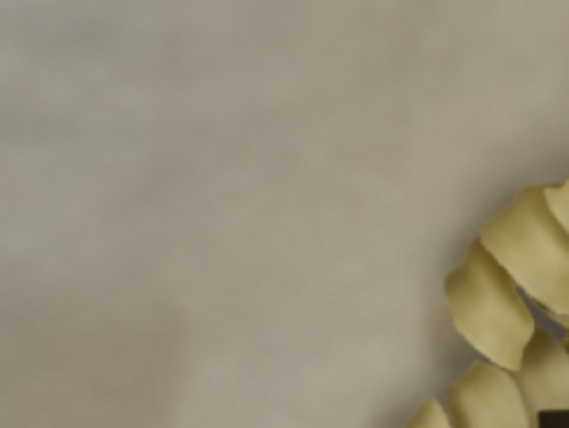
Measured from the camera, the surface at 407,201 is 179 mm away.
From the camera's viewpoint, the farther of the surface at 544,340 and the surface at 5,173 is the surface at 544,340.
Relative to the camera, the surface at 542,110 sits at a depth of 187 mm.
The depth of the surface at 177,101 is 132 mm.
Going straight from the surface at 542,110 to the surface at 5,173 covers 98 mm.
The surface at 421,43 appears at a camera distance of 156 mm.
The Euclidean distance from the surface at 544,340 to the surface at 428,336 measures 22 mm.
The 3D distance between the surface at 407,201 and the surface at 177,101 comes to 58 mm.
